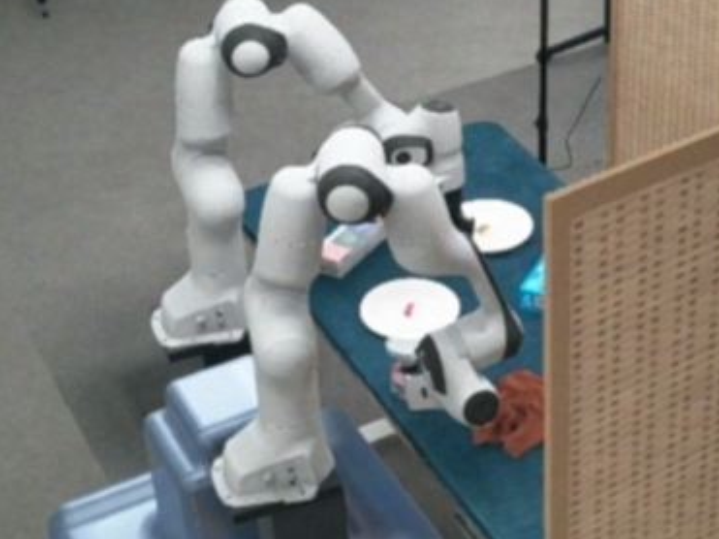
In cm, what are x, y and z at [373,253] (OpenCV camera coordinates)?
(3.0, -3.6, 360.0)

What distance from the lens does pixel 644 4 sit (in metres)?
4.172

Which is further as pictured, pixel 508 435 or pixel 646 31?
pixel 646 31

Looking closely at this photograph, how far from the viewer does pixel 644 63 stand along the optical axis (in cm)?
426.1

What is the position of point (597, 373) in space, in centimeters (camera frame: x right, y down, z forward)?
(27.2, 11.8, 186.9)

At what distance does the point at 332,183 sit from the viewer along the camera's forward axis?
101.09 inches

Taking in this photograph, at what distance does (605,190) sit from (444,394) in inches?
45.55

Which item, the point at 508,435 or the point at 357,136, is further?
the point at 508,435

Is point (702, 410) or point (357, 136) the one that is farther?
point (357, 136)

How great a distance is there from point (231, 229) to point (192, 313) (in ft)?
0.687

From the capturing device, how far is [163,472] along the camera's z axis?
10.545 feet

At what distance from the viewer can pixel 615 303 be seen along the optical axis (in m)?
1.826

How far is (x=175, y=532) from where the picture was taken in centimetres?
329.5

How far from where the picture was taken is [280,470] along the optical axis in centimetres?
293.8

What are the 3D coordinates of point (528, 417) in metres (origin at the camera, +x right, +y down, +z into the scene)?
(0.318, 0.279, 3.099)

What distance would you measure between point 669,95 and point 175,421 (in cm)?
170.0

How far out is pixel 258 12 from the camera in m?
3.025

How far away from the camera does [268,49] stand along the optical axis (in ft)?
9.758

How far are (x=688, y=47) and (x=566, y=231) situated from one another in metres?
2.474

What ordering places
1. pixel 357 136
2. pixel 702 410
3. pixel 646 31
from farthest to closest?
pixel 646 31 > pixel 357 136 > pixel 702 410

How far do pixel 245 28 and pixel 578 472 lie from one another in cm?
132.0

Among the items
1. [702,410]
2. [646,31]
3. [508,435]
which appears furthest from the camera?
[646,31]

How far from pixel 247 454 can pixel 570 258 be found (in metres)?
1.307
